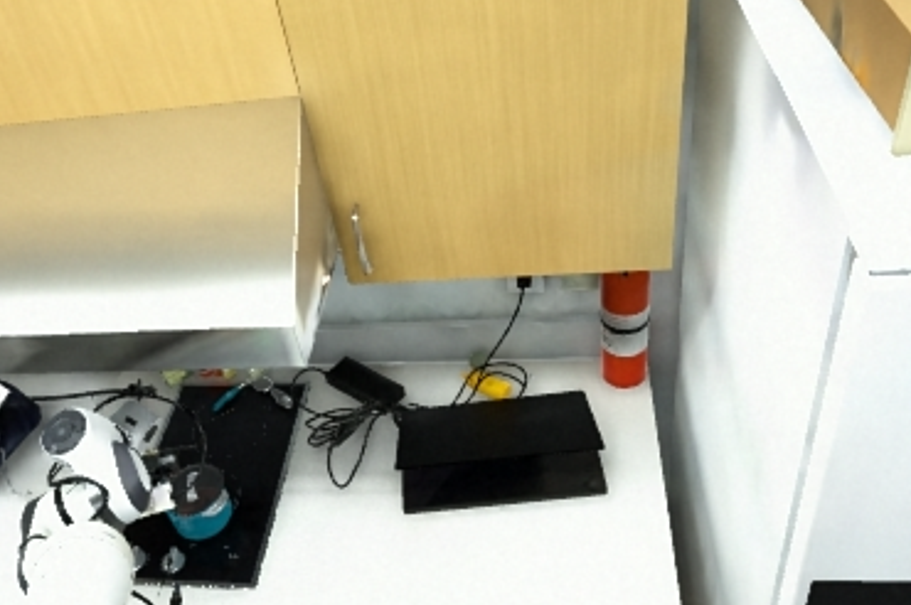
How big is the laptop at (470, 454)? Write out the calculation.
True size ≈ 35.8 cm
Edges: (393, 462), (602, 441)
Apparent size = √((602 - 393)² + (462 - 441)²) = 210 px
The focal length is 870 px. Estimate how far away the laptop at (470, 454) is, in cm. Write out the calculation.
Distance from the camera = focal length × true size / apparent size = 870 × 35.8 / 210 = 148.3 cm
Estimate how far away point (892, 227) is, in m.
0.651
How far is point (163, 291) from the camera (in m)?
1.056
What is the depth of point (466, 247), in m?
1.189
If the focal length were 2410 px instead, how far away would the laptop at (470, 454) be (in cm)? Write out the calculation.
Distance from the camera = focal length × true size / apparent size = 2410 × 35.8 / 210 = 410.8 cm
